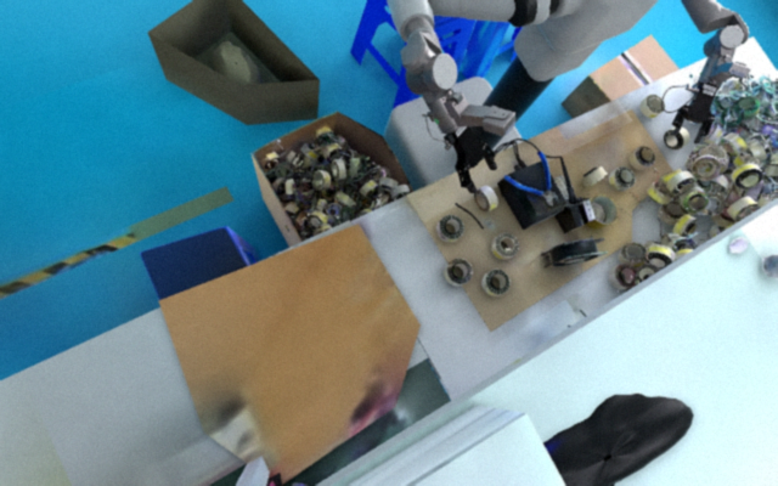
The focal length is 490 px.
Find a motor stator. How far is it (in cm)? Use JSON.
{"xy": [641, 260], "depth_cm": 132.6}
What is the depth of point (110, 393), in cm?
105.5
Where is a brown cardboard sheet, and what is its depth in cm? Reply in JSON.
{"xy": [316, 318], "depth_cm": 117.4}
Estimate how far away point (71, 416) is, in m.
1.030
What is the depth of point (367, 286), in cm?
121.8
